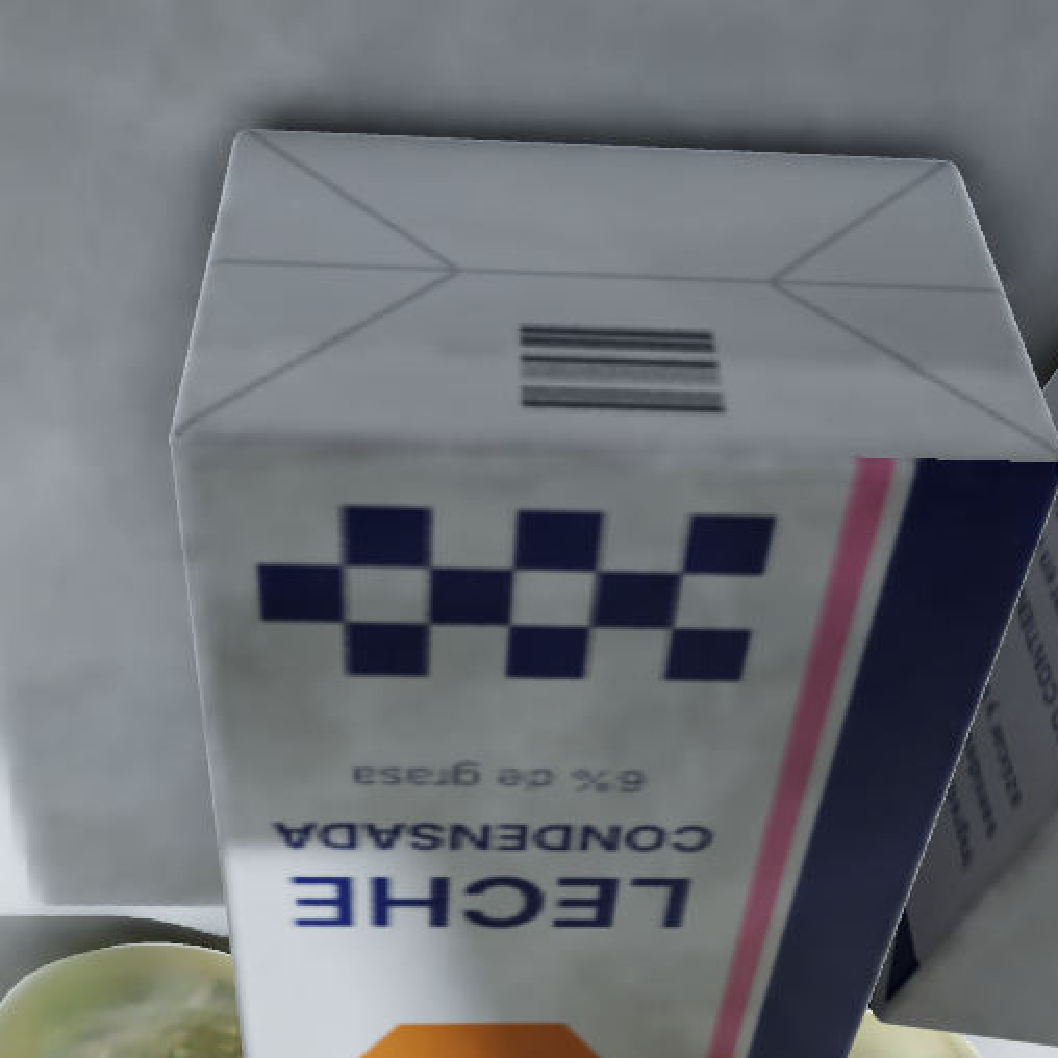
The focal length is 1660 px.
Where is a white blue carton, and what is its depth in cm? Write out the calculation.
Location: (752, 517)
Endpoints: (196, 663), (980, 698)
Size in the image = √((980 − 196)² + (698 − 663)²) = 785 px
Physical size ≈ 6.0 cm
Distance = focal length × physical size ÷ size in the image = 1660 × 6.0 ÷ 785 = 12.7 cm
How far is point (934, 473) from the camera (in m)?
0.114
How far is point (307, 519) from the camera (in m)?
0.114
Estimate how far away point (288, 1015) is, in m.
0.158
